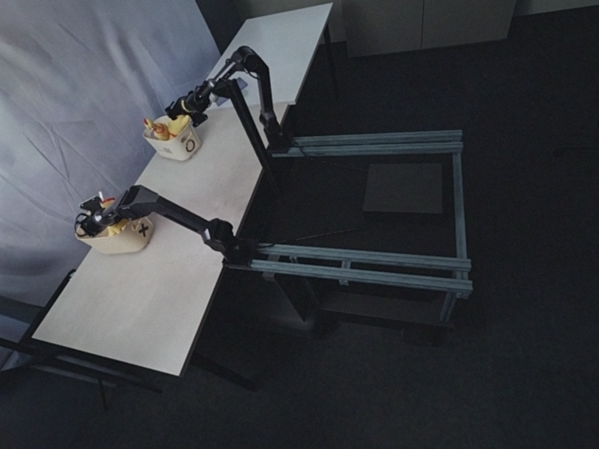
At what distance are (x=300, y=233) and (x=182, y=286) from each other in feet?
1.591

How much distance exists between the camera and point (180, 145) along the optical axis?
1566mm

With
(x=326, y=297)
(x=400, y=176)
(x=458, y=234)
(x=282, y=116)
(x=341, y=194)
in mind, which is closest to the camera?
(x=458, y=234)

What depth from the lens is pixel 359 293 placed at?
1503 mm

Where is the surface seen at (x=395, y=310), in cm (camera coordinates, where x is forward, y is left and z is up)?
(143.0, -43.4, -38.9)

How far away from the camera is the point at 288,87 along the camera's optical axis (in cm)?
179.6

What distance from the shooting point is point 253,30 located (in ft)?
7.892

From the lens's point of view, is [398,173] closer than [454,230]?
No

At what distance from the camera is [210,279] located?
1.165 m

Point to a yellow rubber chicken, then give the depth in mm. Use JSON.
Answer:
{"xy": [164, 132], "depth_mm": 1569}

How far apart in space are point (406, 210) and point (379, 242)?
142mm

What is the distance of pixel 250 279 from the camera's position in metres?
1.717

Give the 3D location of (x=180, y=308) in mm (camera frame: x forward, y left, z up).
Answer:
(1123, 425, -302)

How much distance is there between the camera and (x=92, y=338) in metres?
1.143

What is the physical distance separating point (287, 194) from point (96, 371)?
129.6 centimetres

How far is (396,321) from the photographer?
4.633 ft

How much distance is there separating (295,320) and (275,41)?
186.4 centimetres

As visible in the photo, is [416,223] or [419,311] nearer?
[416,223]
